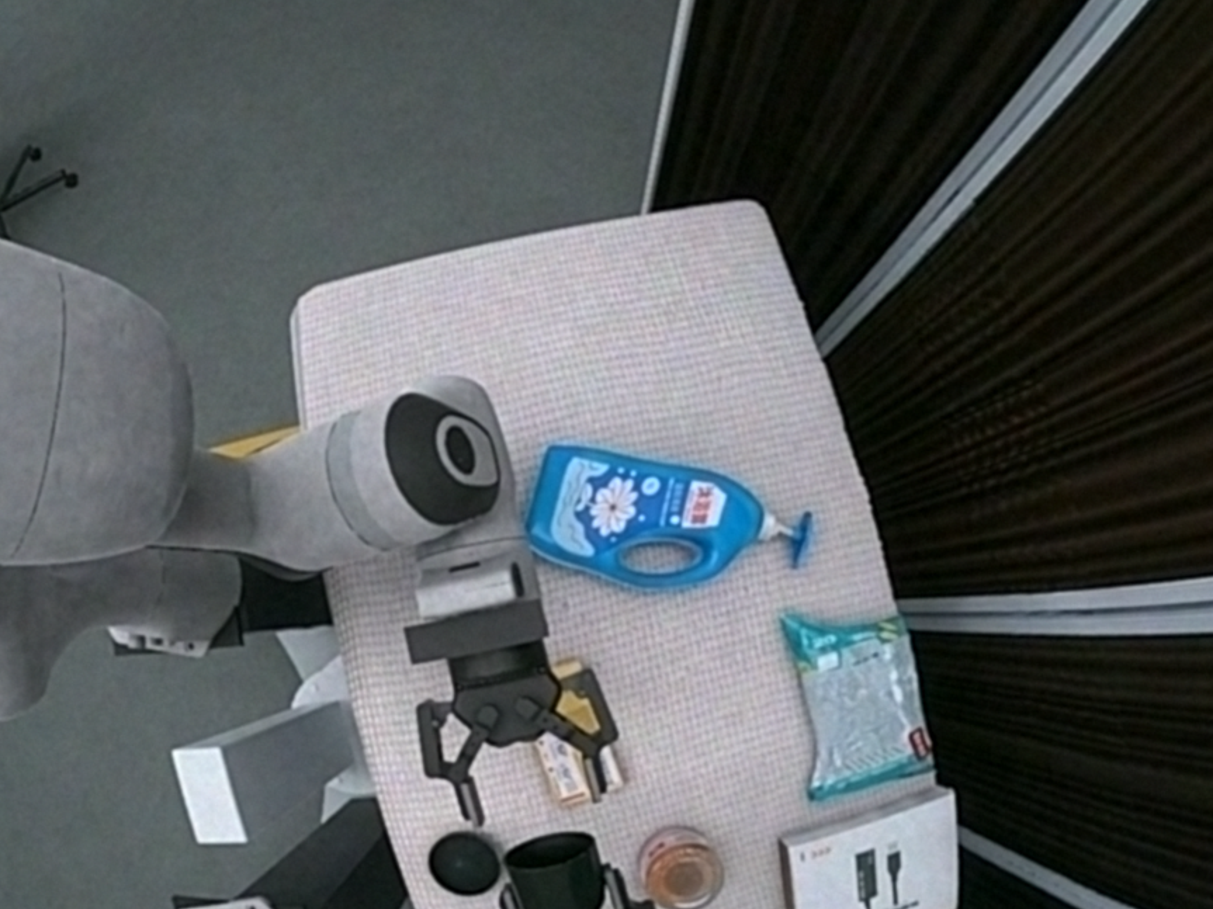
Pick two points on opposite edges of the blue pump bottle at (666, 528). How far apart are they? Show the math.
Real size ≈ 13.1 cm
Endpoints: (655, 589), (679, 465)
Size in the image = sqrt((679 - 655)^2 + (589 - 465)^2) = 126 px
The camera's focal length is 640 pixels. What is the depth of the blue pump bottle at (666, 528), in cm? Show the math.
Distance = focal length * real size / size in the image = 640 * 13.1 / 126 = 66.5 cm
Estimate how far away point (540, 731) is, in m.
0.429
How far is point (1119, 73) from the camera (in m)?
0.390
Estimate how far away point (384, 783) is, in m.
0.613
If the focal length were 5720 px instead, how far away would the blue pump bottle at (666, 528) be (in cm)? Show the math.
Distance = focal length * real size / size in the image = 5720 * 13.1 / 126 = 594.7 cm
